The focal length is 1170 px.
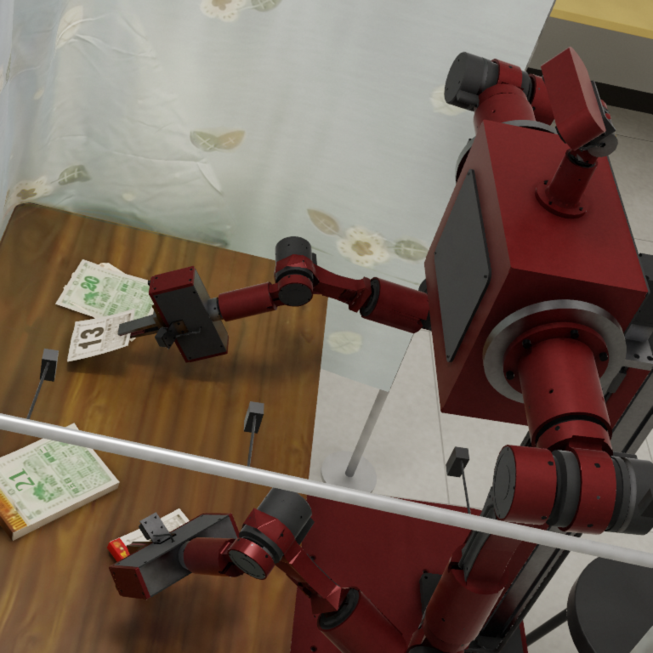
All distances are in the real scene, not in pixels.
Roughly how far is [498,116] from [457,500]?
1378mm

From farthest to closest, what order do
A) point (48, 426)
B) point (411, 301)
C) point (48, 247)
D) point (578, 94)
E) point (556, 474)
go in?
1. point (48, 247)
2. point (411, 301)
3. point (578, 94)
4. point (556, 474)
5. point (48, 426)

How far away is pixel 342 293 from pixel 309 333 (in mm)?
222

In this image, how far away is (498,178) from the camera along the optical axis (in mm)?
1514

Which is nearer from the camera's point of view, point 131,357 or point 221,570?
point 221,570

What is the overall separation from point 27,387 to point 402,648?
76.2 cm

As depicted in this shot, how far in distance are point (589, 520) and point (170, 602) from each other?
2.194 ft

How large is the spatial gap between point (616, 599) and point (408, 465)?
816 millimetres

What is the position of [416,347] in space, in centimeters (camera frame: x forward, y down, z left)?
(324.7, 5.8, -24.9)

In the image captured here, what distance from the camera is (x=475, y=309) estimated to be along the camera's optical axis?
4.900ft

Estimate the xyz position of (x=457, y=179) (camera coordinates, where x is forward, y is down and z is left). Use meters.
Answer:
(1.710, -0.214, -0.191)

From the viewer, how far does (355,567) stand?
2.264 meters

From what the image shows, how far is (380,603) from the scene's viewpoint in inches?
87.45

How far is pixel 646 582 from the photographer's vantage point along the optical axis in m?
2.264

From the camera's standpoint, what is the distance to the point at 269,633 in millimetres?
1667

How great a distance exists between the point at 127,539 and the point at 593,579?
98.1 centimetres

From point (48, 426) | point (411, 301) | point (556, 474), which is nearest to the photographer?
point (48, 426)

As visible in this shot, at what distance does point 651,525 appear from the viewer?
1.282 metres

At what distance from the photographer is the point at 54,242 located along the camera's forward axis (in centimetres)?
211.6

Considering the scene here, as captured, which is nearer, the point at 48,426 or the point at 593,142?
the point at 48,426

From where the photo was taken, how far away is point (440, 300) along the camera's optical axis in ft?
5.426

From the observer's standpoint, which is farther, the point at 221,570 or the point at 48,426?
the point at 221,570

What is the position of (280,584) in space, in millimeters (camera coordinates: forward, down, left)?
(1728, 381, 68)
